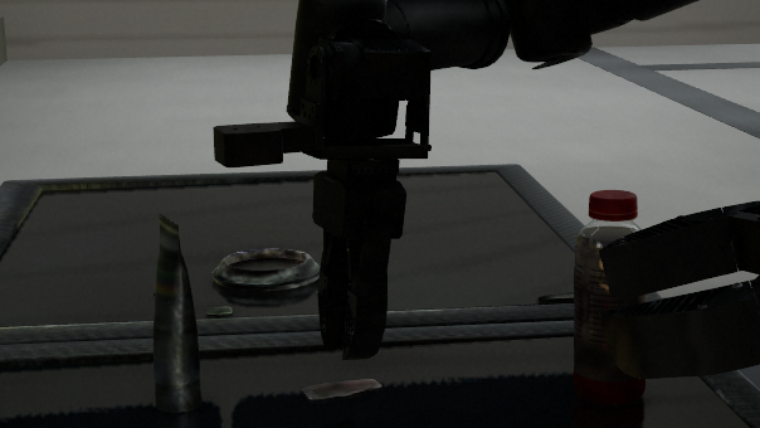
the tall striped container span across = 3.4 centimeters.
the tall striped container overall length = 16.0 centimeters.
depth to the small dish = 144.3 centimeters.
